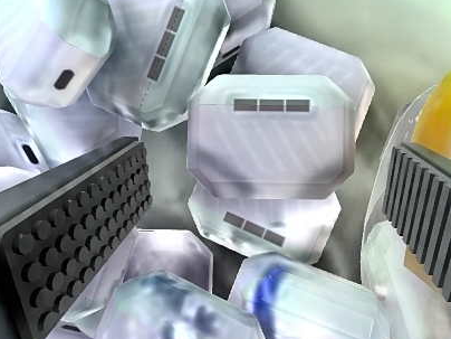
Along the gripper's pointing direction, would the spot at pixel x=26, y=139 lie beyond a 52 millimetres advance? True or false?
false
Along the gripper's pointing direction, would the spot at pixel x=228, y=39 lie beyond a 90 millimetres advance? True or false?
false
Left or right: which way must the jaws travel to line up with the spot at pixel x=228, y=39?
left
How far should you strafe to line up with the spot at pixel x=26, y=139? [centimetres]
9.8 centimetres to the left
